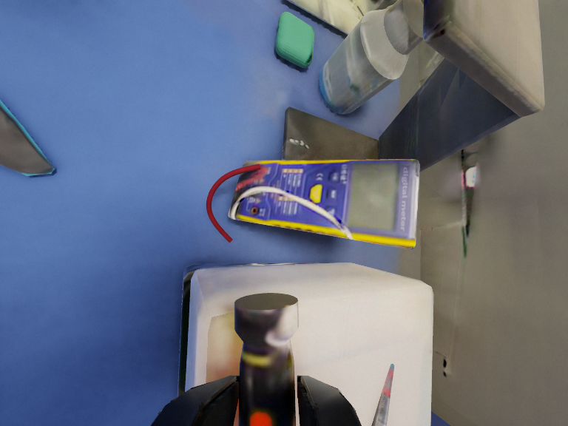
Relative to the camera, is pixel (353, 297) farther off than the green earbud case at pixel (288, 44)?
no
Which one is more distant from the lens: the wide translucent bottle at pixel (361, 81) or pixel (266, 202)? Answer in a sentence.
Between the wide translucent bottle at pixel (361, 81) and pixel (266, 202), the one lying at greater depth is the wide translucent bottle at pixel (361, 81).
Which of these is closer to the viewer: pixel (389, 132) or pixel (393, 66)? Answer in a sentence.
Pixel (389, 132) and pixel (393, 66) differ in depth, and the closer of them is pixel (393, 66).
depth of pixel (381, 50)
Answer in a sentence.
Along the camera's viewing axis, pixel (381, 50) is 19 cm out.
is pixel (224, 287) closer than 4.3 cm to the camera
no
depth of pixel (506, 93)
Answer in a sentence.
From the viewpoint of this photo, pixel (506, 93) is 8 cm away.
